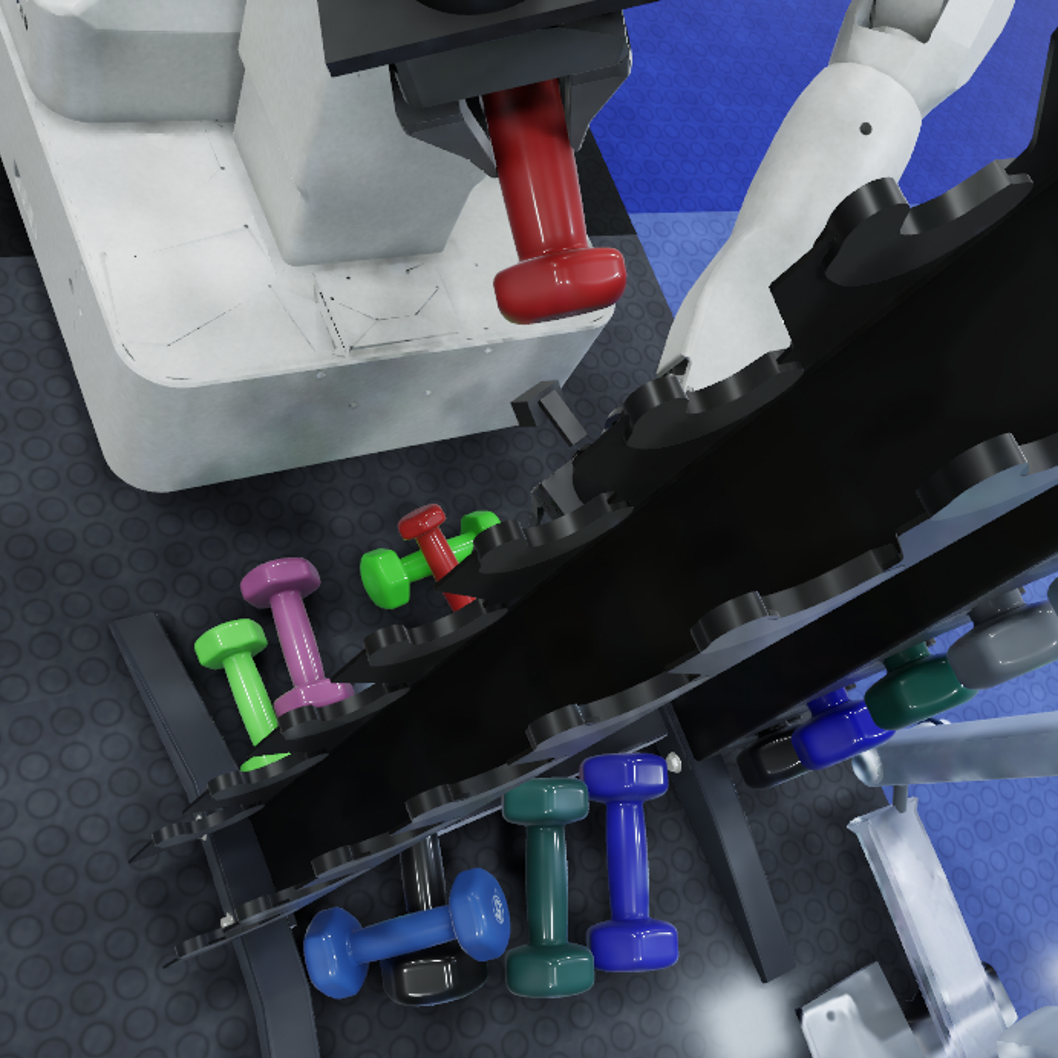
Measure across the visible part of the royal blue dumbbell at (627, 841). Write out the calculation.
True size ≈ 20.3 cm
Edges: (623, 753), (633, 972)
Size in the image = sqrt((633 - 623)^2 + (972 - 753)^2) = 219 px
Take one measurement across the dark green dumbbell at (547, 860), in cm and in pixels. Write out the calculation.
True size ≈ 19.6 cm
Edges: (546, 777), (550, 998)
Size in the image = sqrt((550 - 546)^2 + (998 - 777)^2) = 221 px
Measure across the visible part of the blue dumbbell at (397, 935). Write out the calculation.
True size ≈ 18.0 cm
Edges: (304, 960), (508, 907)
Size in the image = sqrt((508 - 304)^2 + (960 - 907)^2) = 211 px
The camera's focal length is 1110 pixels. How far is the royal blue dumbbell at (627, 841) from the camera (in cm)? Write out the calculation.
Depth = focal length * true size / size in the image = 1110 * 20.3 / 219 = 102.9 cm
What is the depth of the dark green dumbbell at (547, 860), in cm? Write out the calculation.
Depth = focal length * true size / size in the image = 1110 * 19.6 / 221 = 98.4 cm
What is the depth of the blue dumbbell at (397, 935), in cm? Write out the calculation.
Depth = focal length * true size / size in the image = 1110 * 18.0 / 211 = 94.7 cm
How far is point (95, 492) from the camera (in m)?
1.102
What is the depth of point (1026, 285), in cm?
39.6
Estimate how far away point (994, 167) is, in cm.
36.6
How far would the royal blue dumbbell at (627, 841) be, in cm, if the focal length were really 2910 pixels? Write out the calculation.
Depth = focal length * true size / size in the image = 2910 * 20.3 / 219 = 269.7 cm
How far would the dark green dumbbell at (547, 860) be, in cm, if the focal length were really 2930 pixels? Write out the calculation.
Depth = focal length * true size / size in the image = 2930 * 19.6 / 221 = 259.9 cm
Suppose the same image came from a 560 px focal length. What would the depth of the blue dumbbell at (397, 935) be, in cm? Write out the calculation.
Depth = focal length * true size / size in the image = 560 * 18.0 / 211 = 47.8 cm
